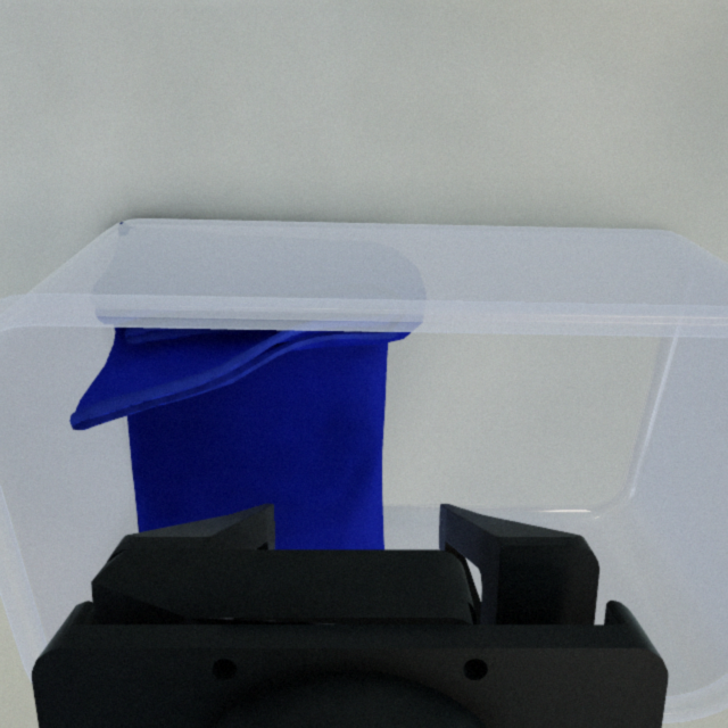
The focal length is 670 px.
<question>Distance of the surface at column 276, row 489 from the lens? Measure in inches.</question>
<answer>About 9.9 in</answer>
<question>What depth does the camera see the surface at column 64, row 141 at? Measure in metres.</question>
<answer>About 0.226 m</answer>
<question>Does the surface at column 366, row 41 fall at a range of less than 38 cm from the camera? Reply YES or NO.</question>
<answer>YES</answer>
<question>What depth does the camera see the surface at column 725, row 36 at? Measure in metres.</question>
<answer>About 0.214 m</answer>
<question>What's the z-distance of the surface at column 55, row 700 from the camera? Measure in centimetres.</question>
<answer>About 10.8 cm</answer>
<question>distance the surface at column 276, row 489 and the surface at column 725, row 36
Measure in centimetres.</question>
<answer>About 21.6 cm</answer>
